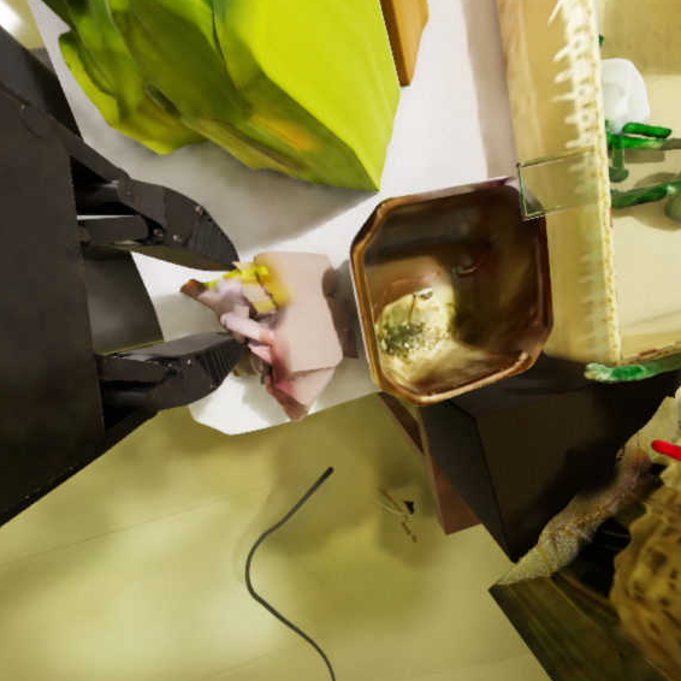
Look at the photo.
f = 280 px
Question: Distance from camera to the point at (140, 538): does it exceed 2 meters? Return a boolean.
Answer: False

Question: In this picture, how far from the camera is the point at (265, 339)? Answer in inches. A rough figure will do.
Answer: Approximately 6 inches.

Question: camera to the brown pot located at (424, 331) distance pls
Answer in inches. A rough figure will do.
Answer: Approximately 9 inches.

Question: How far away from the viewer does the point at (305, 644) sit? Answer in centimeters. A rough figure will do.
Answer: Approximately 93 centimeters.

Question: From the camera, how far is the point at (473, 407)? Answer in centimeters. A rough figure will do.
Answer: Approximately 21 centimeters.

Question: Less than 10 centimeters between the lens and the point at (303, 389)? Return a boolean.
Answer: False

